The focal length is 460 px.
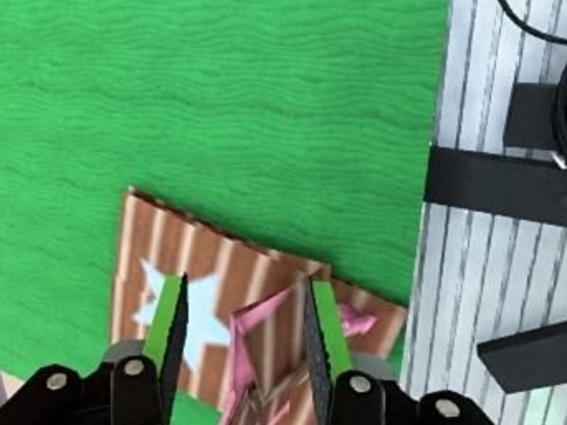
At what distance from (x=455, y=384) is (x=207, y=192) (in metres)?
0.45

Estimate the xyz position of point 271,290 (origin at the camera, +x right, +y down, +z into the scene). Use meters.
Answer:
(-0.011, 0.050, 0.316)

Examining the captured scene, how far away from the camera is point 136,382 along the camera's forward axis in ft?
0.38

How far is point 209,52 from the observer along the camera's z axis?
275 millimetres

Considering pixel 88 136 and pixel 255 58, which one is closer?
pixel 255 58

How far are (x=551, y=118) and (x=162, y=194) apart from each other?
13.35 inches

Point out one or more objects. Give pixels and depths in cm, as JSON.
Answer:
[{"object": "board", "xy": [174, 70], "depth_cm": 28.7}]

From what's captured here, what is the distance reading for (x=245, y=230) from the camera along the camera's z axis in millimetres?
328

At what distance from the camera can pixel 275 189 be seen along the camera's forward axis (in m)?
0.31

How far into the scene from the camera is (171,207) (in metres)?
0.34

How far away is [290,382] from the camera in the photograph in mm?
307

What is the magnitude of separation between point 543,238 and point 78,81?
0.46 meters

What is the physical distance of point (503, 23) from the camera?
0.43 m

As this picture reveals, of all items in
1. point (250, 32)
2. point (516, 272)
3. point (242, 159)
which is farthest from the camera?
point (516, 272)

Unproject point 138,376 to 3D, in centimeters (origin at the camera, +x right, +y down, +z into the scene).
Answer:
(-3.8, 4.1, 11.7)

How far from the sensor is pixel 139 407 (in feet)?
0.36

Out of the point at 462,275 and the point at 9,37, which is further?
the point at 462,275

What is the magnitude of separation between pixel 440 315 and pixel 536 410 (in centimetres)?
14.6
